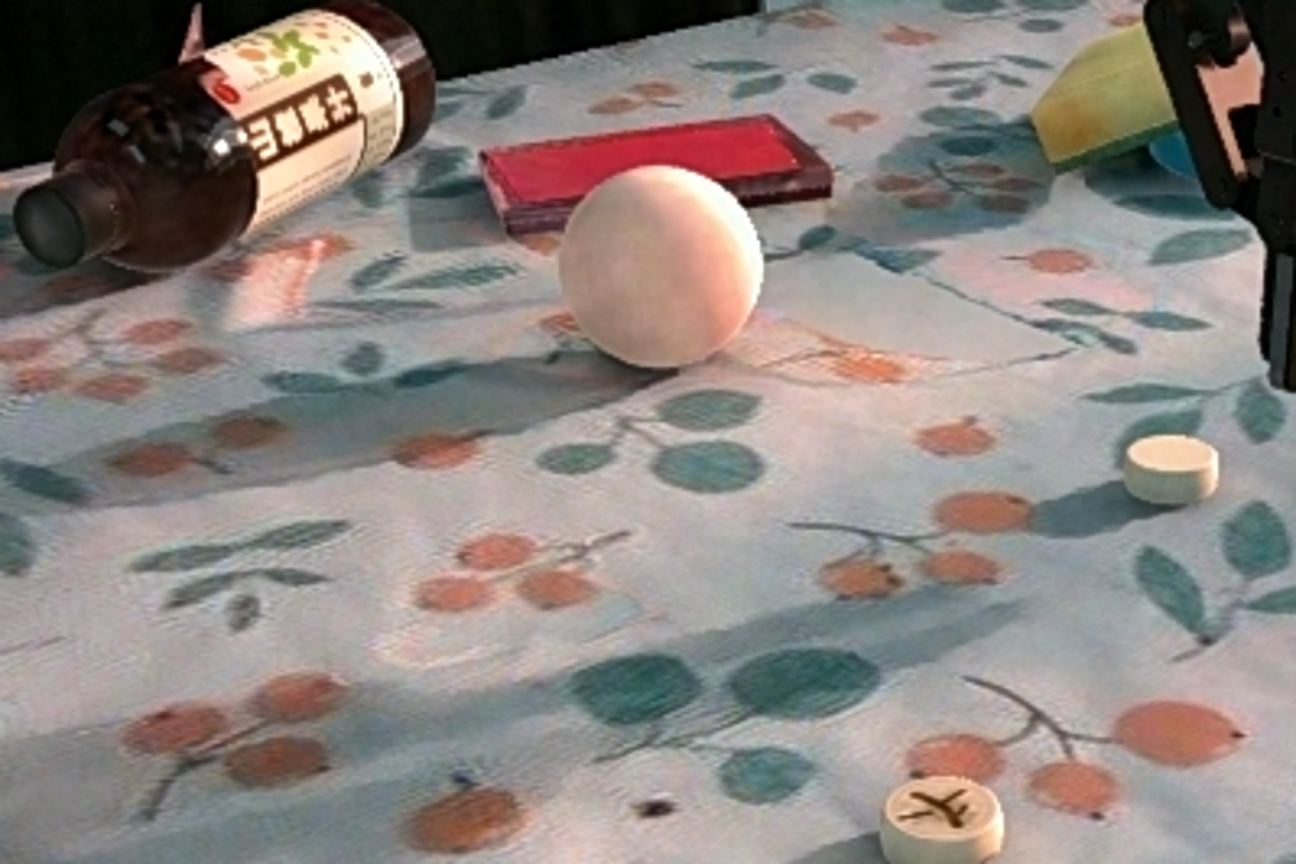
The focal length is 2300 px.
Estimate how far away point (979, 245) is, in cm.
81.3
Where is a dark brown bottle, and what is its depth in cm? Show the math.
Pixel: (310, 105)
Endpoints: (191, 22), (291, 210)
Size in pixels = sqrt((291 - 191)^2 + (210 - 22)^2) = 213 px
Actual size: about 8.2 cm
Distance = focal length * actual size / size in pixels = 2300 * 8.2 / 213 = 88.5 cm
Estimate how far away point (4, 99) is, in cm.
108.6
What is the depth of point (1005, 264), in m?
0.795
